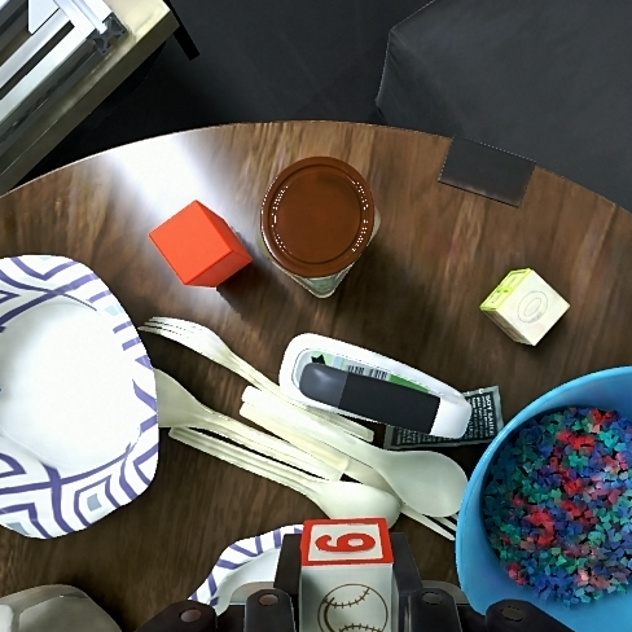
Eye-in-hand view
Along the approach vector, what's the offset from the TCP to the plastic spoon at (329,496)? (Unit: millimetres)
roughly 126 millimetres
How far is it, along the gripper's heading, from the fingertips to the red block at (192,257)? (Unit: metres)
roughly 0.074 metres
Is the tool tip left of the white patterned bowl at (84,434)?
no
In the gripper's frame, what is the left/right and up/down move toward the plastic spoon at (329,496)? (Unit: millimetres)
4 millimetres left / 27 millimetres down
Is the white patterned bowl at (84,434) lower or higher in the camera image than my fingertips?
higher
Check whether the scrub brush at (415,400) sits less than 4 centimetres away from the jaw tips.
no
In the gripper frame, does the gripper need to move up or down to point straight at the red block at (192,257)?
up
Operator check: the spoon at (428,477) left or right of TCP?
right
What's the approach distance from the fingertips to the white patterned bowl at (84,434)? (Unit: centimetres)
roughly 12.7 centimetres
